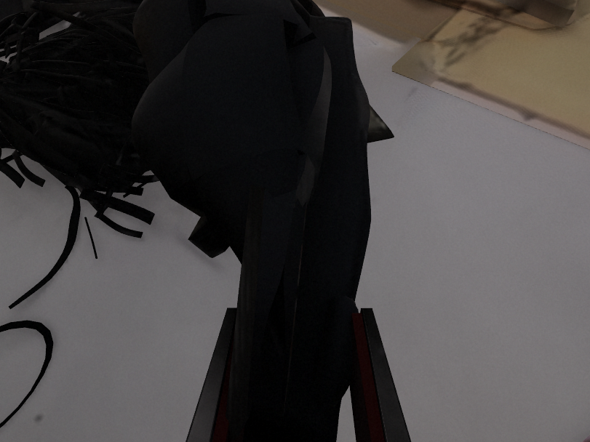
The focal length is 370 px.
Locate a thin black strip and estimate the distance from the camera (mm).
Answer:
(48, 339), 303 mm

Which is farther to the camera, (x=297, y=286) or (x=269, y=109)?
(x=269, y=109)

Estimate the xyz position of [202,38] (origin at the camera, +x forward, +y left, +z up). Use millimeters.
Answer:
(159, 40, 79)

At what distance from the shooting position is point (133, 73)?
411 millimetres

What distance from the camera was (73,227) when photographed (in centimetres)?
35.9

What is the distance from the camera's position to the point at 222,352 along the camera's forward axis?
3.89 inches

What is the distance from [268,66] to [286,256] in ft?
0.249

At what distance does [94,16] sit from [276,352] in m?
0.575

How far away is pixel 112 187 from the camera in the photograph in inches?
14.27

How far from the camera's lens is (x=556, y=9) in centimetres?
50.4

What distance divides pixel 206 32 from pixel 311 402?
154 mm

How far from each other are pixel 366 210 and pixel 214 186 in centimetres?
5.8

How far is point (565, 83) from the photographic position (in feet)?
1.498

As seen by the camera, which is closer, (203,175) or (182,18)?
(203,175)

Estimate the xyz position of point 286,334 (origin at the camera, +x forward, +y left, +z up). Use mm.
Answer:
(96, 2, -30)

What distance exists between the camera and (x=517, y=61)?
0.482 meters

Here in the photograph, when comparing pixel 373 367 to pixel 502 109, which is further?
pixel 502 109

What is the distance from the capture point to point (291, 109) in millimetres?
129
